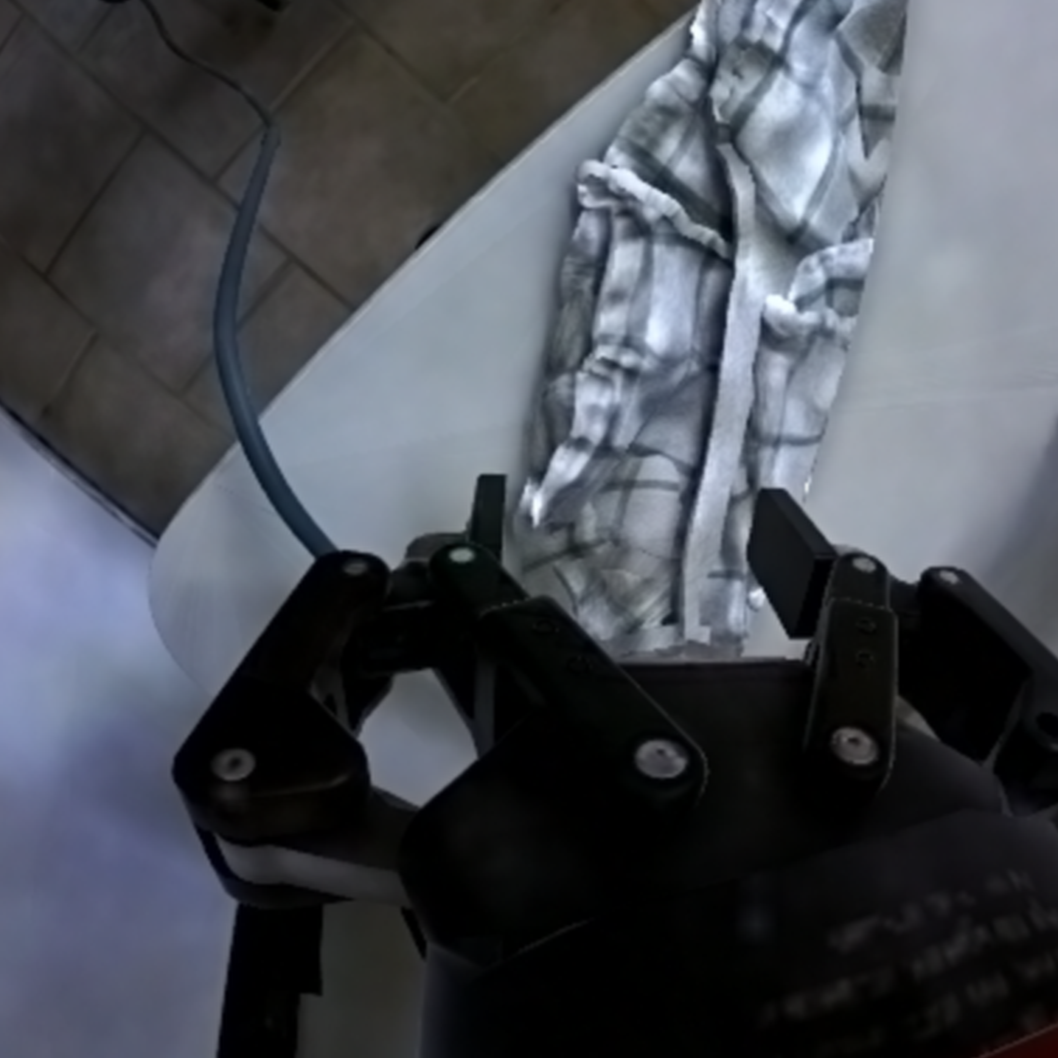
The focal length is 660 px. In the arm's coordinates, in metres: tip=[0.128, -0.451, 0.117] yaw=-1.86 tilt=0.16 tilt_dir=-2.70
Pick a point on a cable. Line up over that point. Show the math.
Cable: pixel (225, 335)
Where the gripper would land: (588, 413)
Offset right in the image: about -0.125 m
Offset up in the image: about 0.020 m
Image right, in the arm's axes = (cos(yaw), sin(yaw)) = (cos(-1.86), sin(-1.86)) = (-0.285, -0.958)
Image up, in the arm's axes = (-sin(yaw), cos(yaw)) = (0.958, -0.285)
Move = offset right * image right + offset up * image up = -0.125 * (-0.285, -0.958) + 0.020 * (0.958, -0.285) = (0.055, 0.114) m
Target = tip + move = (0.128, -0.451) + (0.055, 0.114) = (0.183, -0.337) m
Length of the move = sqrt(0.055^2 + 0.114^2) = 0.127 m
Lined up already (within 0.02 m)? 0.127 >= 0.02, so no
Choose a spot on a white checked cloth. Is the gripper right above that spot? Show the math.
White checked cloth: pixel (683, 268)
Where the gripper would land: (588, 413)
Offset right in the image: about 0.027 m
Offset up in the image: about 0.050 m
Image right, in the arm's axes = (cos(yaw), sin(yaw)) = (cos(-1.86), sin(-1.86)) = (-0.285, -0.958)
Image up, in the arm's axes = (-sin(yaw), cos(yaw)) = (0.958, -0.285)
Move = offset right * image right + offset up * image up = 0.027 * (-0.285, -0.958) + 0.050 * (0.958, -0.285) = (0.040, -0.040) m
Target = tip + move = (0.128, -0.451) + (0.040, -0.040) = (0.168, -0.491) m
Length of the move = sqrt(0.040^2 + (-0.040)^2) = 0.057 m
Lined up (within 0.02 m)? 0.057 >= 0.02, so no
